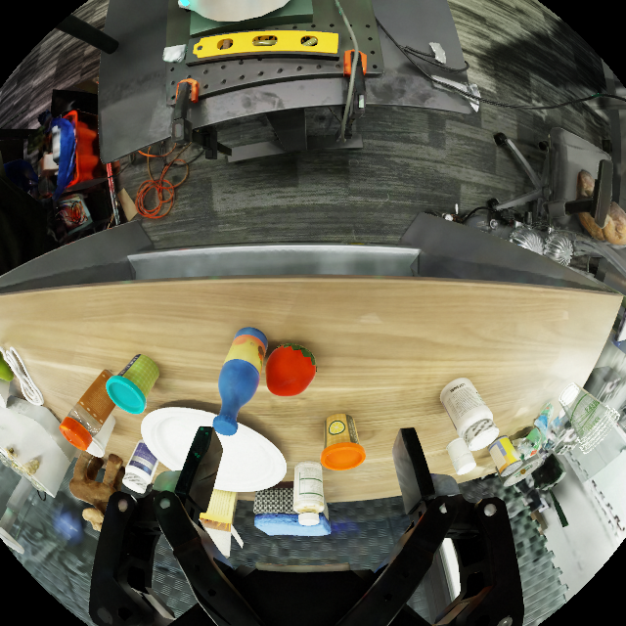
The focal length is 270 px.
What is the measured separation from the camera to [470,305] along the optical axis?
24.1 cm

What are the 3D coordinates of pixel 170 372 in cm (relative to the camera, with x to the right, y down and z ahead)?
(-16.5, 6.9, 27.3)

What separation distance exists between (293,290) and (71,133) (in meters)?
1.329

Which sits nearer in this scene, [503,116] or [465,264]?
[465,264]

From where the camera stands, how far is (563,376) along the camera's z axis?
307 mm

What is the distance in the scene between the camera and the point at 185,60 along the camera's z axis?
0.210m

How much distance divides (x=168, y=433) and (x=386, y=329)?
337 millimetres

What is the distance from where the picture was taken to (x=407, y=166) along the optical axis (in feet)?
3.578

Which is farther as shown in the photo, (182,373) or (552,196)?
(552,196)

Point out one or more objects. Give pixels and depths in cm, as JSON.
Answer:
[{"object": "spirit level", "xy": [332, 43], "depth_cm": 21.2}, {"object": "blue bottle", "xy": [252, 339], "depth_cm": 23.0}, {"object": "office chair", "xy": [565, 167], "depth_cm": 59.5}]

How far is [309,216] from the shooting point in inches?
47.44

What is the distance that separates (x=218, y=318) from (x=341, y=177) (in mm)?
1108

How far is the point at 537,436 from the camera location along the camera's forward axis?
12.87 inches

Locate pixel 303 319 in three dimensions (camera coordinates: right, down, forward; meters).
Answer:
(-0.009, 0.006, 0.245)

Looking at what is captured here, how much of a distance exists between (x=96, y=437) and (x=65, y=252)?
80.1cm

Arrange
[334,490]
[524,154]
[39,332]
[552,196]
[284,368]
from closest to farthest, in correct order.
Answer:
[284,368] → [39,332] → [334,490] → [552,196] → [524,154]

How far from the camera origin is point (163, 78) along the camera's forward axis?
0.775 ft

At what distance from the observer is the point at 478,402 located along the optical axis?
243 mm
